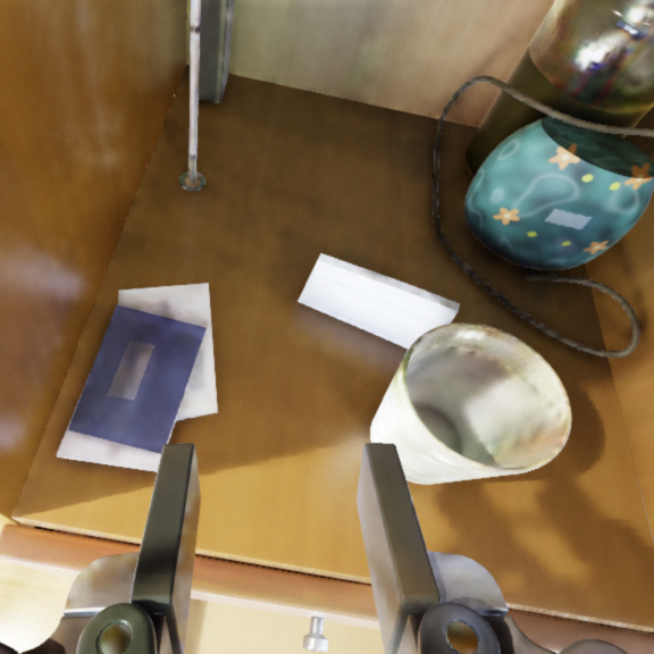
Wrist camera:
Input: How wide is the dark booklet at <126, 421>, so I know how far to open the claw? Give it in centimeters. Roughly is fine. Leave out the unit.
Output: 7
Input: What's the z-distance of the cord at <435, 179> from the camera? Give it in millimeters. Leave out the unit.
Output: 395
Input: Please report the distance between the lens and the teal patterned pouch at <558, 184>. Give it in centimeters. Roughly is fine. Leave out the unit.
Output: 30
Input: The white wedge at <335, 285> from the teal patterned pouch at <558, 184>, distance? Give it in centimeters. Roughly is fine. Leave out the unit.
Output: 15
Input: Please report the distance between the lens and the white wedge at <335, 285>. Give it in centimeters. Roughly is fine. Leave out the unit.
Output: 31
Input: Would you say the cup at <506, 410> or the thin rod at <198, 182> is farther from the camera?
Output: thin rod
